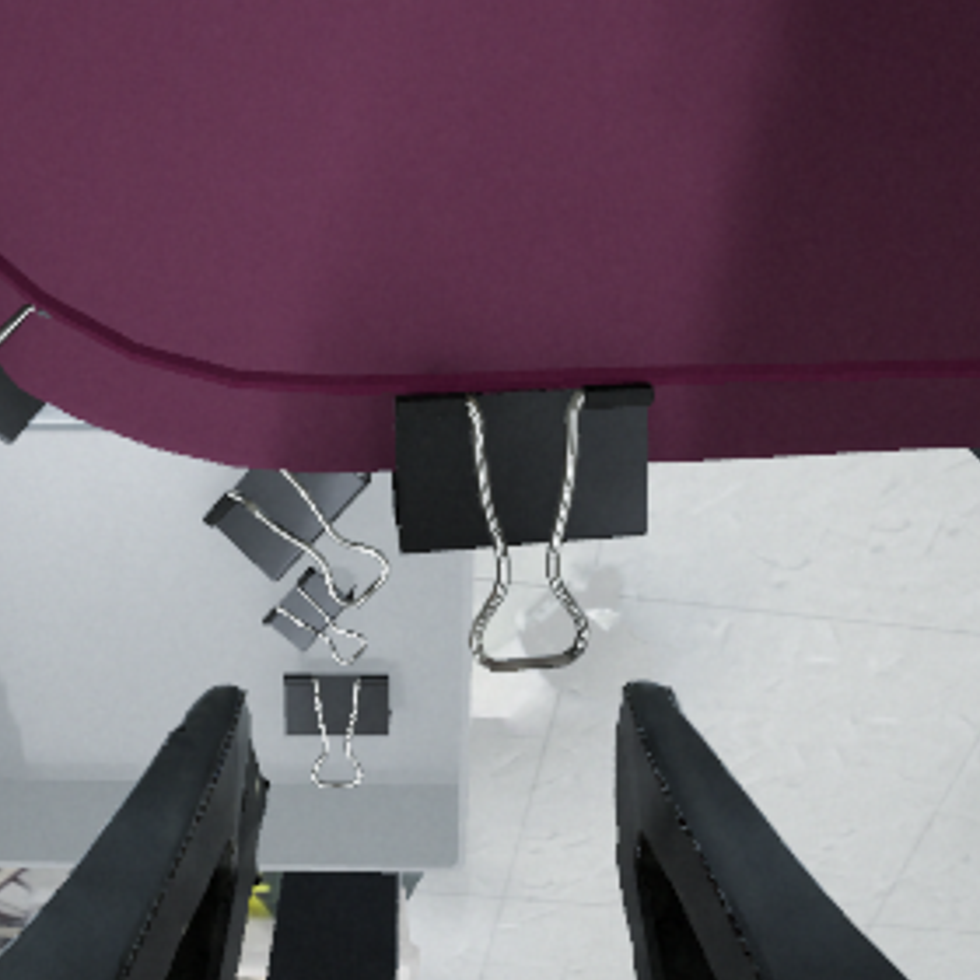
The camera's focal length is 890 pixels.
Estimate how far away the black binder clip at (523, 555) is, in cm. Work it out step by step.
Physical size ≈ 2.4 cm
Opposite edges: (523, 392), (523, 672)
Apparent size = 672 − 392 = 280 px
Depth = focal length × physical size ÷ apparent size = 890 × 2.4 ÷ 280 = 7.6 cm
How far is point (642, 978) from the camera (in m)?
0.086
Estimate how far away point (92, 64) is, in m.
0.069
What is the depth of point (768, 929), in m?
0.063
